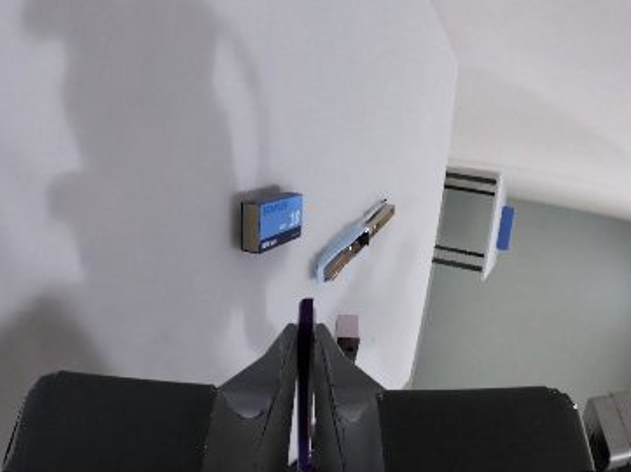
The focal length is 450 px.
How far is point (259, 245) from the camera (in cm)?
25.1
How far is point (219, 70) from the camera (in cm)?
20.8
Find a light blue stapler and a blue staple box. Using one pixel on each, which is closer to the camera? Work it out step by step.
Light blue stapler: at (331, 261), depth: about 35.7 cm
Blue staple box: at (285, 215), depth: about 27.1 cm
Comparison: 27.1 < 35.7
Closer: blue staple box
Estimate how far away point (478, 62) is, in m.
0.725
